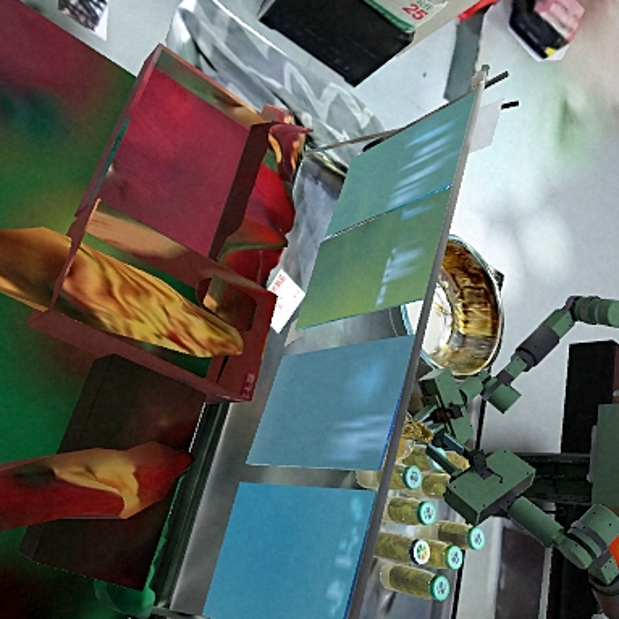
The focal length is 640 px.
[request] Is the filled jar near x=406, y=581 further back in the scene than point x=487, y=343?
A: Yes
B: No
[reply] B: No
[request] The black plastic crate near x=341, y=36: less than 6 meters from camera?
A: No
B: Yes
[reply] B: Yes
[request] How far is the filled jar near x=406, y=581 located from the black plastic crate near x=341, y=36?
A: 1.00 meters
B: 2.12 meters
C: 1.45 meters
[reply] B: 2.12 meters
[request] distance camera point x=189, y=220
A: 1.42 meters
B: 0.70 meters
[reply] A: 1.42 meters
